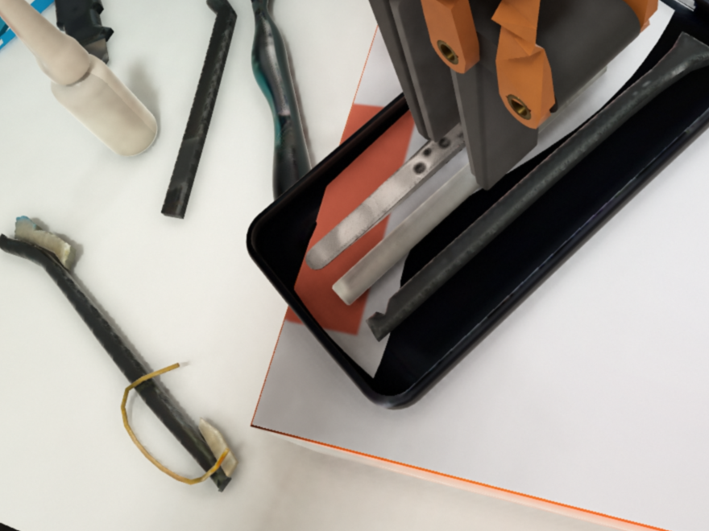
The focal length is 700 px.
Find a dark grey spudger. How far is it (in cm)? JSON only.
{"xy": [618, 110], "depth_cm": 22.2}
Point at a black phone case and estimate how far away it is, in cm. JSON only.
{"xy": [586, 203], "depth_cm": 21.6}
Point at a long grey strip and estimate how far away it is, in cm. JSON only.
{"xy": [433, 204], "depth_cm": 21.7}
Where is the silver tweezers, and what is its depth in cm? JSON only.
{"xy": [388, 191], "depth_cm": 22.9}
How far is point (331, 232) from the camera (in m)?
0.228
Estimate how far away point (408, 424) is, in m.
0.198
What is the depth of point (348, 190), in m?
0.235
